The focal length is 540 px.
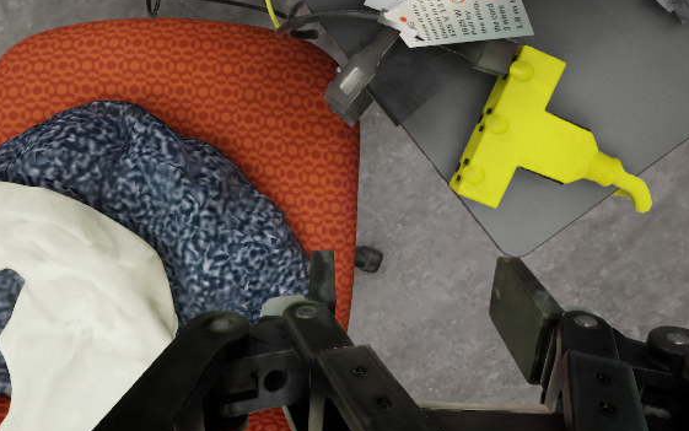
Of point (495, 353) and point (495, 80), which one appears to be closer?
point (495, 80)

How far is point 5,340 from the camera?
19.90 inches

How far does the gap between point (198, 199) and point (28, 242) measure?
0.168 m

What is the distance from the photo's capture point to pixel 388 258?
3.888 feet

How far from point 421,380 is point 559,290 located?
14.28 inches

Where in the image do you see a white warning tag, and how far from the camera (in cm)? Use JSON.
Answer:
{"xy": [421, 19], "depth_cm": 34.6}

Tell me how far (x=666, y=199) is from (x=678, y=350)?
1184mm

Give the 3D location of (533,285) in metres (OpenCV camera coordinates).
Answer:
(0.053, 0.020, 0.152)

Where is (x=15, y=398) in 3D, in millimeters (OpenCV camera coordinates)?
(-305, 169, 485)

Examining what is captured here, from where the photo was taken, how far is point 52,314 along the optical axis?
51.4cm

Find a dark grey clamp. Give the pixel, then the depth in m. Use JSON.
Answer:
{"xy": [359, 69], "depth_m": 0.361}

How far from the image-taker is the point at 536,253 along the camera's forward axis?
1168 millimetres

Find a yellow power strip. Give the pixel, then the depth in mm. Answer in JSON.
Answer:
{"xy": [517, 100], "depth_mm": 366}

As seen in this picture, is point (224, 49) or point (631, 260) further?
point (631, 260)

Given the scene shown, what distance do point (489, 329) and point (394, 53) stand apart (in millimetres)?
924

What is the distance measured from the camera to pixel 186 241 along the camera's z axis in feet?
1.909

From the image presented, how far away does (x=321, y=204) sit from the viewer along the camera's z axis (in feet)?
2.154

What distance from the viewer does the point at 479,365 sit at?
3.972 ft

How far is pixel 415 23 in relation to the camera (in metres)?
0.352

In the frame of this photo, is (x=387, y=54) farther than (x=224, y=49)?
No
